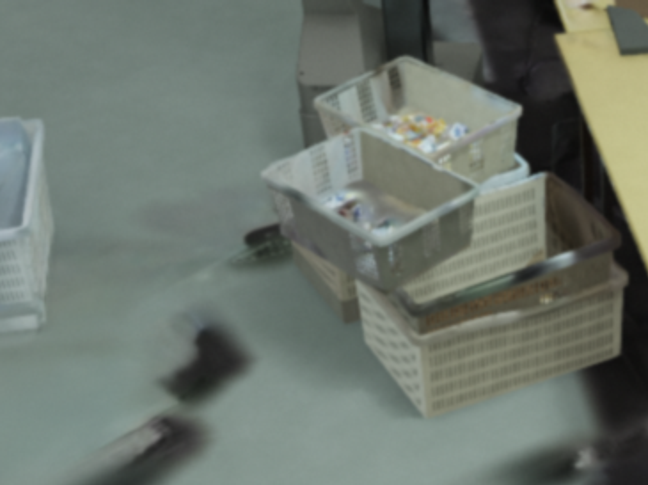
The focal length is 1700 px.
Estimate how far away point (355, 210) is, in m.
4.405
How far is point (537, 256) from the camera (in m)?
4.696
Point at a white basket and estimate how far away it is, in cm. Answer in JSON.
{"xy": [421, 183], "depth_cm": 436.5}
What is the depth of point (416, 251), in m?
4.167
